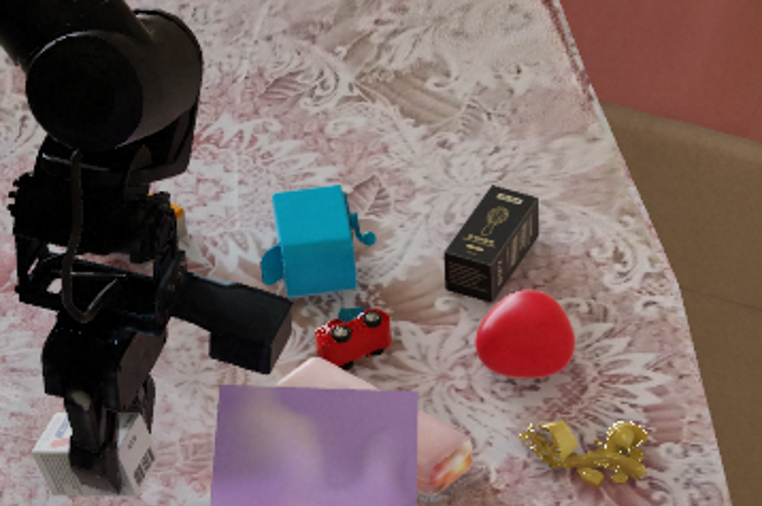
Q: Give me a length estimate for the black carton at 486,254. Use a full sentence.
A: Lengthwise, the black carton at 486,254 comes in at around 0.09 m.
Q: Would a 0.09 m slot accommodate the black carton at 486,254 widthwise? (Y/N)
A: Y
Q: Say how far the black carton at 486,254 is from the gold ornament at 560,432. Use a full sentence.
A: The distance of the black carton at 486,254 from the gold ornament at 560,432 is about 0.19 m.
